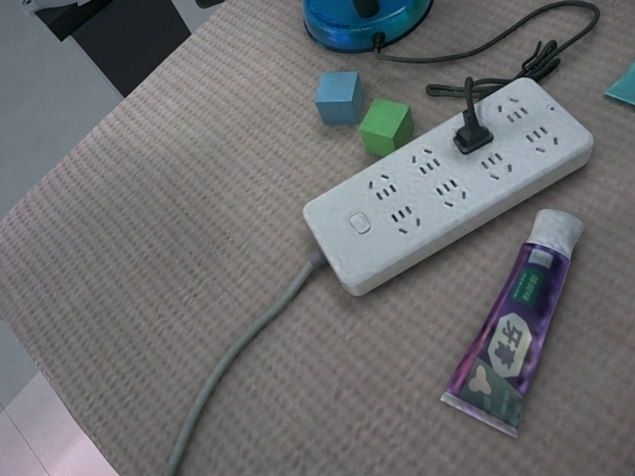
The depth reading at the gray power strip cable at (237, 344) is 45.8 cm.
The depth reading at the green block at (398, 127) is 48.0 cm.
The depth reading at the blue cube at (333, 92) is 51.8 cm.
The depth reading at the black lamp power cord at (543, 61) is 49.6 cm.
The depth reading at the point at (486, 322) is 40.3 cm.
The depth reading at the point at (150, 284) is 51.8 cm.
